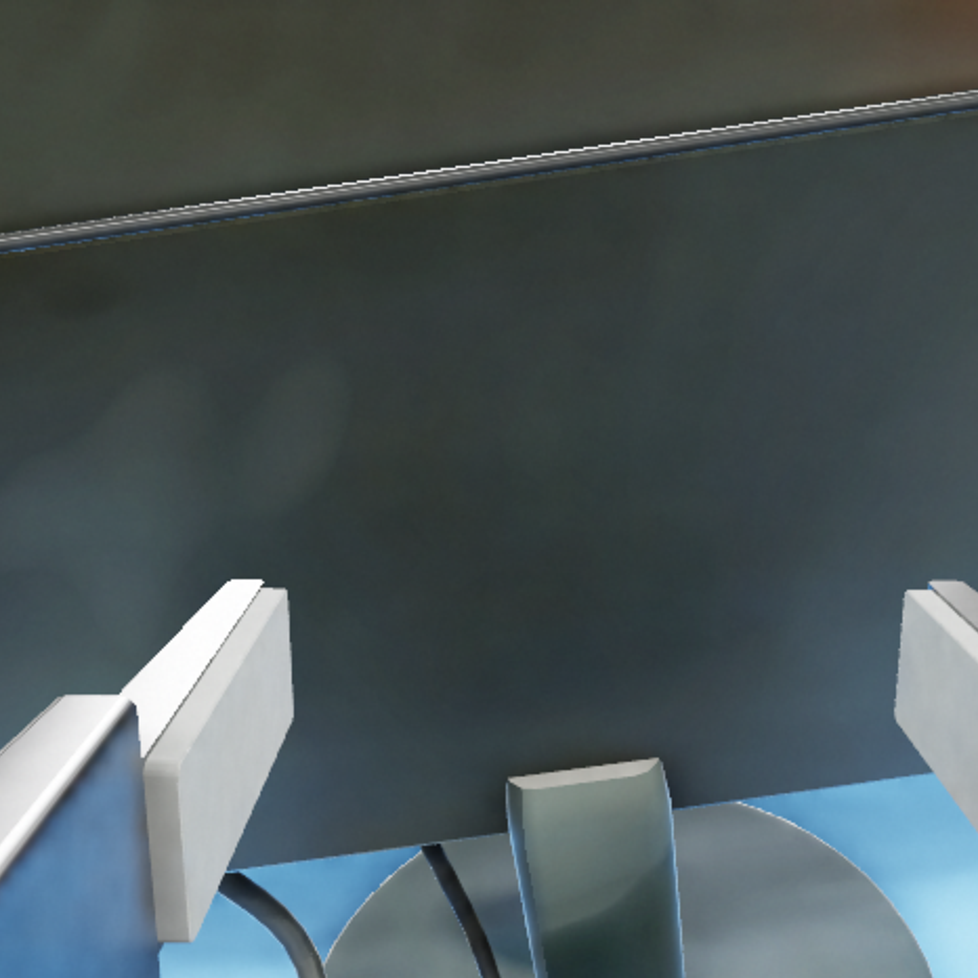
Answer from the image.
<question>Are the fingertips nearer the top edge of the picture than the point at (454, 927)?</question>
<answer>Yes</answer>
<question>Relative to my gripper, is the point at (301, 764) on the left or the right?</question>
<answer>Left</answer>
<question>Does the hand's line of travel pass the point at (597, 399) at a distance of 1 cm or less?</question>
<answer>No</answer>
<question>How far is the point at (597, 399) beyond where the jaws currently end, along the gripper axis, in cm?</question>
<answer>3.8 cm</answer>
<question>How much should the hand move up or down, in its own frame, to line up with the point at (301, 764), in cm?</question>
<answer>5.1 cm down</answer>
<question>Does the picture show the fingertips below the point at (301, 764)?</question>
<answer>No</answer>
